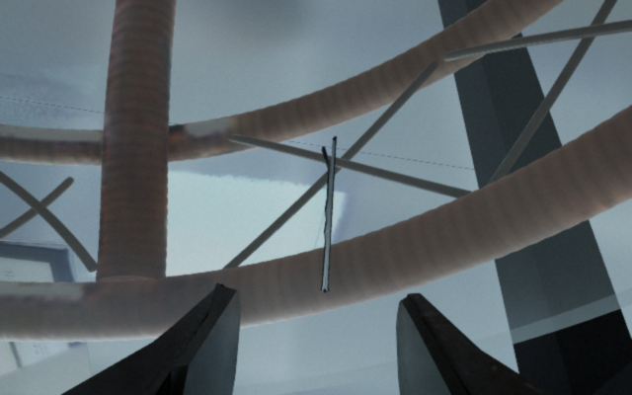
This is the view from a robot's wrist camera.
Q1. At what distance from the camera does the bobby pin at pixel x=327, y=212 appear? Measure in centimeters. No need to be exact.
A1. roughly 15 cm

Q2. I'd like to know how much farther pixel x=573, y=370 is than pixel x=204, y=308 from where the camera is. Measure in centimeters. No need to be exact.
A2. roughly 18 cm

Q3. I need to know: is pixel x=420, y=309 nearer the camera than pixel x=508, y=393 is? (Y/N)
A3. N

Q4. How far away does pixel x=193, y=360 sit from the point where this was shot? Measure in centimeters. No need to be exact.
A4. roughly 9 cm

Q5. What's the distance from my viewpoint to pixel x=145, y=354? Measure in centimeters. No need to be exact.
A5. roughly 10 cm

Q6. What's the distance to pixel x=197, y=313 from the camera position? Measure in centimeters. No need to be exact.
A6. roughly 12 cm

Q7. What's the straight distance from the bobby pin at pixel x=327, y=212 over to pixel x=573, y=370? Measure in centimeters. No need to be exact.
A7. roughly 21 cm

